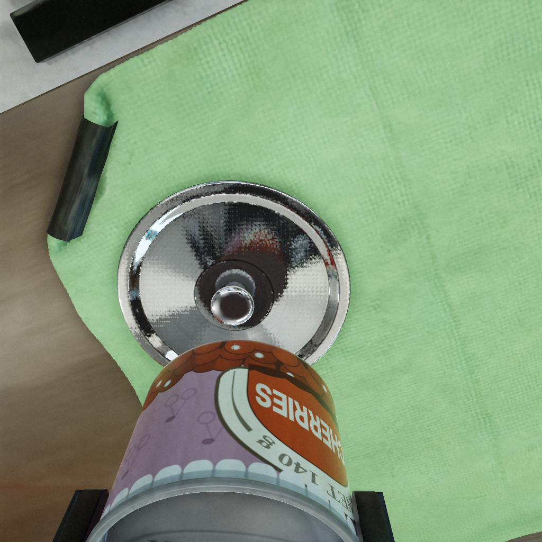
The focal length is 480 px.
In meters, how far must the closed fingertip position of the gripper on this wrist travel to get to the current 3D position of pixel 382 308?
0.107

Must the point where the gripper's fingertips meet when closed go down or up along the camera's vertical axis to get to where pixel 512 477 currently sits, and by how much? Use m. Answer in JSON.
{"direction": "down", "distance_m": 0.047}

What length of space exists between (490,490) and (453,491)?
20 millimetres

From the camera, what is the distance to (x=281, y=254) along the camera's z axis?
0.638 ft

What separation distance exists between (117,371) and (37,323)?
0.041 metres

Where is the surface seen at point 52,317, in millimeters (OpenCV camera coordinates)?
(-97, 21, 212)

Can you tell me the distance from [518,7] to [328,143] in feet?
0.251

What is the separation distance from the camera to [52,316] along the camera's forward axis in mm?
212

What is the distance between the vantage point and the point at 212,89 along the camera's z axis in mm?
171

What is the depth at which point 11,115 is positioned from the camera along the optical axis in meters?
0.177

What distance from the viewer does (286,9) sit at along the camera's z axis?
0.161m

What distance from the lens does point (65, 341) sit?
217 mm

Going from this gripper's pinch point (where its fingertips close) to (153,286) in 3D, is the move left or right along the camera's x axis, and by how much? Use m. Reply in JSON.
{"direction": "left", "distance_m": 0.039}

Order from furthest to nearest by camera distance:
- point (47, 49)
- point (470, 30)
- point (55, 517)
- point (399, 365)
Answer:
1. point (47, 49)
2. point (55, 517)
3. point (399, 365)
4. point (470, 30)

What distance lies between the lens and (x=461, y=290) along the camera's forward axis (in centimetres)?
20.5

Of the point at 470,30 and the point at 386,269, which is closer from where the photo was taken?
the point at 470,30

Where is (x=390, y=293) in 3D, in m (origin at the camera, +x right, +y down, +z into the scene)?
(0.052, 0.010, 0.206)

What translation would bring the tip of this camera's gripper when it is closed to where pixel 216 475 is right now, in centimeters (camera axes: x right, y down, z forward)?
(-0.1, -1.9, -3.2)

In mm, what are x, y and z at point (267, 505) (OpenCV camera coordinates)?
(-1, 53, 109)

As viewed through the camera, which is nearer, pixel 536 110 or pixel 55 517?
pixel 536 110

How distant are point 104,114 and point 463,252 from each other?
0.150 metres

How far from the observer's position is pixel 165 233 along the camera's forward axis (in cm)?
19.2

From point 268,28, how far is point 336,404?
0.165 meters

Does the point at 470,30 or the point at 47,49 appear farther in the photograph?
the point at 47,49

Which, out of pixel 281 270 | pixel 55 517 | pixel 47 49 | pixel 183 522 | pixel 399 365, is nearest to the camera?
pixel 183 522

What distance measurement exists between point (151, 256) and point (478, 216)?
0.437 feet

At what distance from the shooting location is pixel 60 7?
76.4 centimetres
